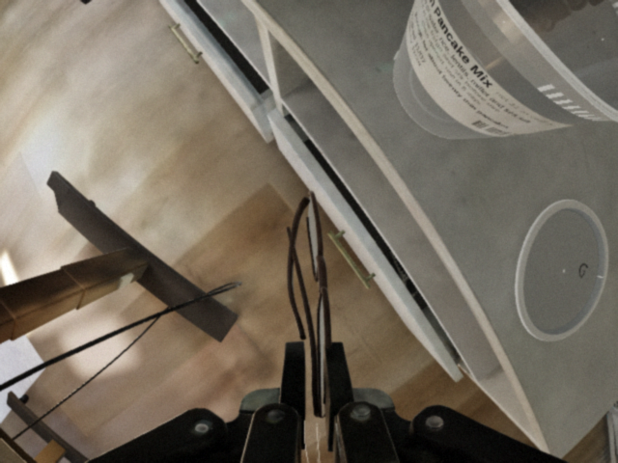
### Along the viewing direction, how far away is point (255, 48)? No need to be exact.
Approximately 15 in.

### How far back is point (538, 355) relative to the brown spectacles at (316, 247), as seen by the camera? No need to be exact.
Approximately 2 in.

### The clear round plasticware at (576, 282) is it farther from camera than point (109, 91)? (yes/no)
No.

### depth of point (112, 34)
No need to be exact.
Approximately 30 in.

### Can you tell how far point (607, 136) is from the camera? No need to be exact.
Approximately 8 in.

